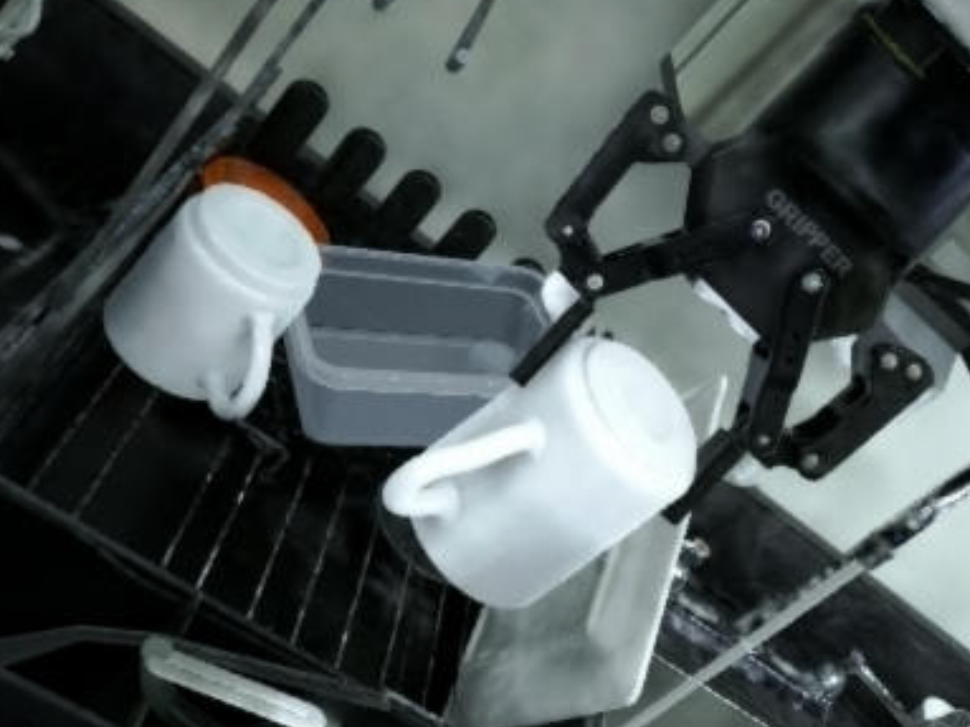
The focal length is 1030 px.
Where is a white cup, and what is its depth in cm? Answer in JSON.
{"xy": [586, 485], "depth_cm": 34.0}
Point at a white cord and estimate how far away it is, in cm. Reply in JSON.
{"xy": [11, 18], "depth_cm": 60.1}
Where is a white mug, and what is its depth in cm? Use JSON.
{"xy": [219, 282], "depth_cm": 49.9}
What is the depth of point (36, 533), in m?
0.334
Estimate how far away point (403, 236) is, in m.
0.697
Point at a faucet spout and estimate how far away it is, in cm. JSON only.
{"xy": [872, 556], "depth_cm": 71.2}
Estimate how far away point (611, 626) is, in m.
0.454
